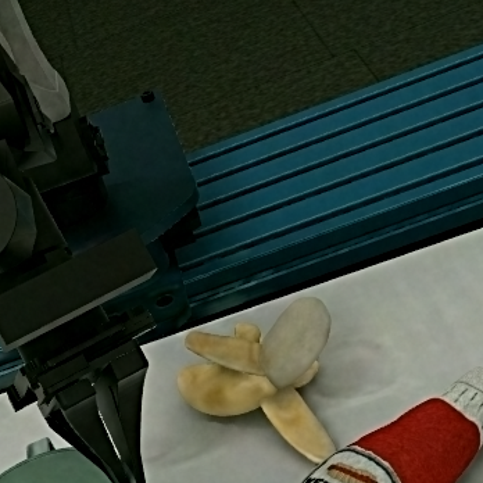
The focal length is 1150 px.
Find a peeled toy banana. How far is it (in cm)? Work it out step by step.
Location: (232, 376)
Edge pixels: (177, 386), (309, 381)
Size in pixels = sqrt((309 - 177)^2 + (386 - 381)^2) = 132 px
Real size ≈ 9.7 cm
Distance = focal length * real size / size in pixels = 1150 * 9.7 / 132 = 84.5 cm
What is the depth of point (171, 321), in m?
0.958
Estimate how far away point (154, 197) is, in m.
0.984
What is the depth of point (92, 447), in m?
0.677
